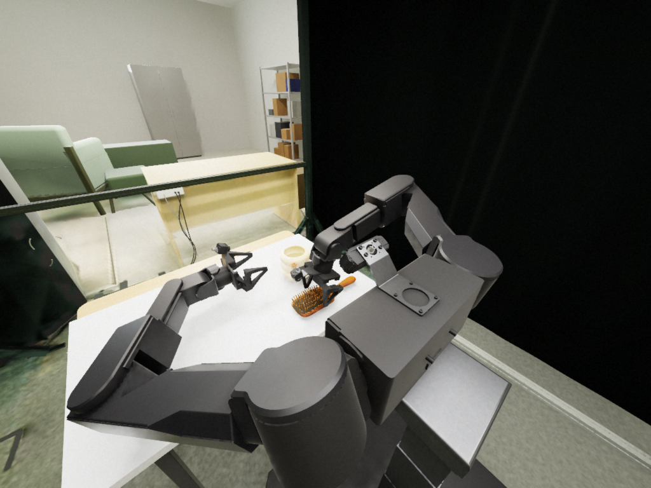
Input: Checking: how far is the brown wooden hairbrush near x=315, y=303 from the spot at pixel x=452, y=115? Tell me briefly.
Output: It comes to 1399 mm.
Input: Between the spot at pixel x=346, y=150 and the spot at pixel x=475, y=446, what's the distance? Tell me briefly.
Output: Roughly 1999 mm in a straight line.
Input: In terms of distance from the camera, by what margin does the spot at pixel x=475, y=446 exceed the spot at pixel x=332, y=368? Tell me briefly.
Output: The spot at pixel x=475, y=446 sits 44 mm further back.
